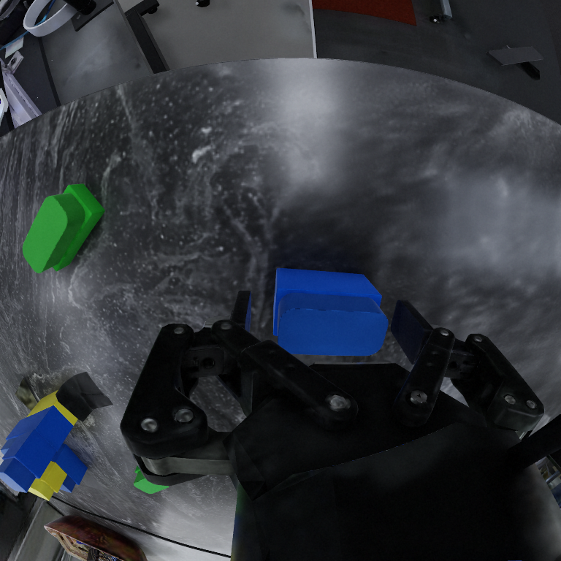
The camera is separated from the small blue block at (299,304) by 14.2cm.
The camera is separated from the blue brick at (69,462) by 27.0cm.
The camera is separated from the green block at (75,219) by 14.5cm.
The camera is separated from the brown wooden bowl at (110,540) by 39.5cm.
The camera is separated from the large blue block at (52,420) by 18.6cm.
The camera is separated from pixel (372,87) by 14.7cm.
